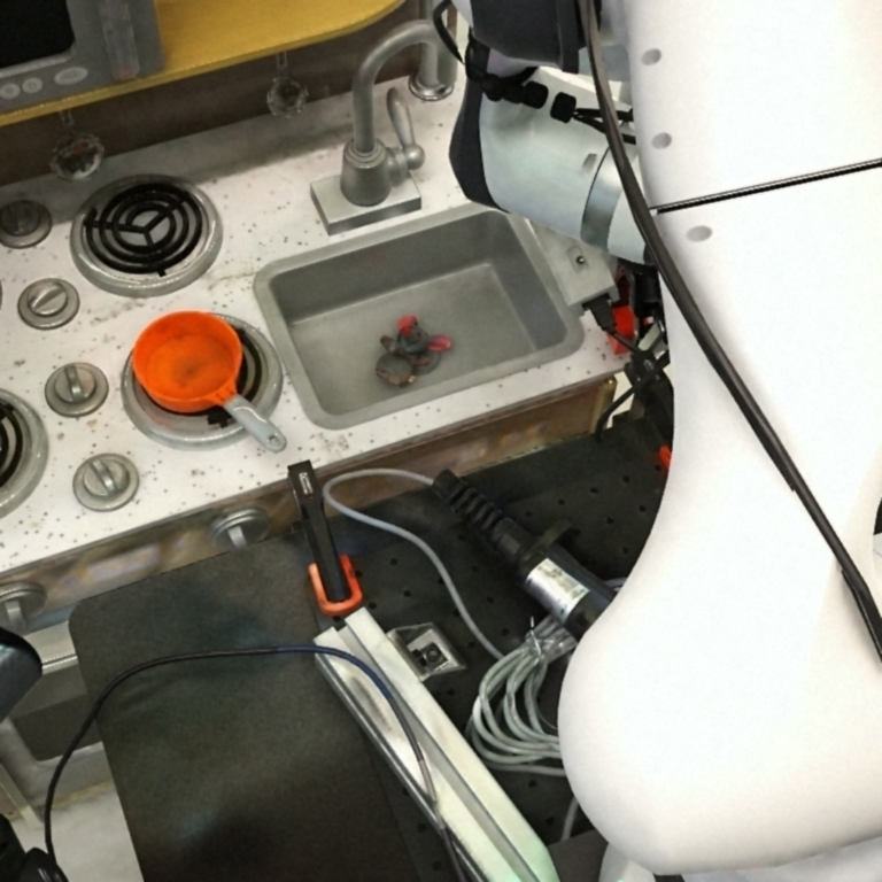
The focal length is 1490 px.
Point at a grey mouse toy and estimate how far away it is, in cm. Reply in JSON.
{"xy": [409, 348], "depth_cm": 134.8}
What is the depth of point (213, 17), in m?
1.14
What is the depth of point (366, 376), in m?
1.35
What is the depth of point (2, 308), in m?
1.29
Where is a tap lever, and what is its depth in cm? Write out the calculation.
Location: (401, 122)
Endpoints: (388, 89), (414, 169)
Size in the image = √((414 - 388)² + (169 - 89)²) = 84 px
True size ≈ 7.4 cm
Depth = focal length × true size / size in the image = 1490 × 7.4 / 84 = 131.3 cm
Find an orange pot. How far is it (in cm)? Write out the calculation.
Location: (186, 374)
Endpoints: (204, 409), (236, 333)
Size in the image = √((236 - 204)² + (409 - 333)²) = 82 px
True size ≈ 6.9 cm
Depth = focal length × true size / size in the image = 1490 × 6.9 / 82 = 125.4 cm
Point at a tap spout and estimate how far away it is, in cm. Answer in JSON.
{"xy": [372, 66], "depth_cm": 121.8}
